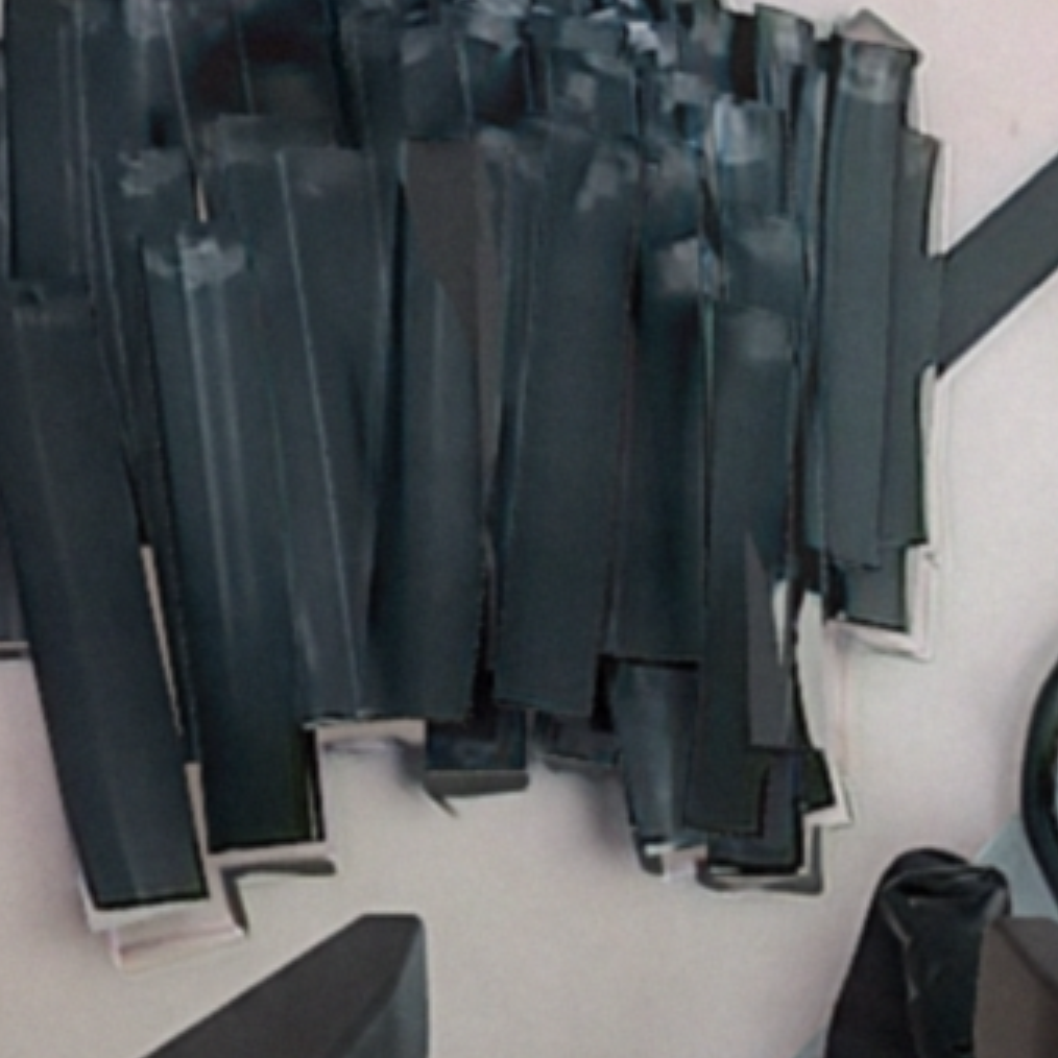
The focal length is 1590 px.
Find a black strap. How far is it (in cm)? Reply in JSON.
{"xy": [430, 680], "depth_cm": 31.0}
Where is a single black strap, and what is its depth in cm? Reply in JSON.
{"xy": [971, 273], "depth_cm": 37.5}
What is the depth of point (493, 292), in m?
0.323
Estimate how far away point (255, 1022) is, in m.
0.084
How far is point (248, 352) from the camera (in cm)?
31.1
